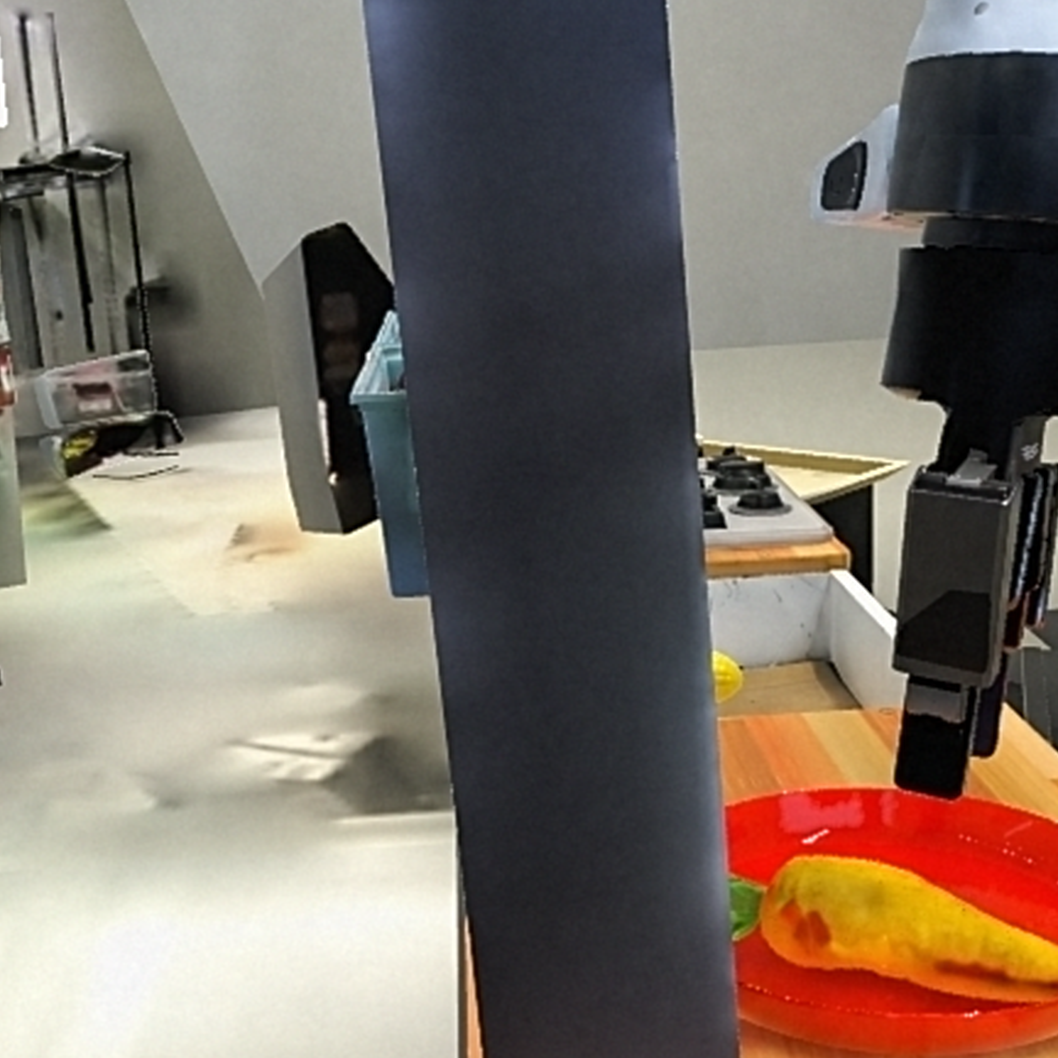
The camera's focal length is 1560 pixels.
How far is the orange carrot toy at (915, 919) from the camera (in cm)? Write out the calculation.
Actual span: about 3.4 cm
Opposite edges: (904, 977), (923, 878)
Span in the image = sqrt((923 - 904)^2 + (977 - 878)^2) = 101 px
Distance from the camera = focal length * actual span / span in the image = 1560 * 3.4 / 101 = 52.5 cm
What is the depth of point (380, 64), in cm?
39.6
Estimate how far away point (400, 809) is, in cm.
210.8
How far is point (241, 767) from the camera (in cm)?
228.9
